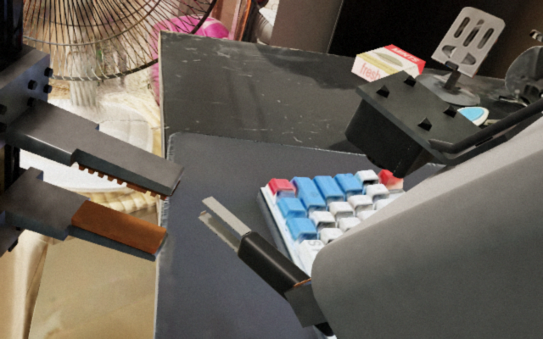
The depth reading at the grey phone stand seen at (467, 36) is 0.69m.
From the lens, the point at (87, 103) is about 0.96m away.
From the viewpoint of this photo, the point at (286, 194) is 0.42m away.
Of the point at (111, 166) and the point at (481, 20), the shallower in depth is the point at (111, 166).
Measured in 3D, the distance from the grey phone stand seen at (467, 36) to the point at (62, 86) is 0.75m.
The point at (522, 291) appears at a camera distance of 0.09m.
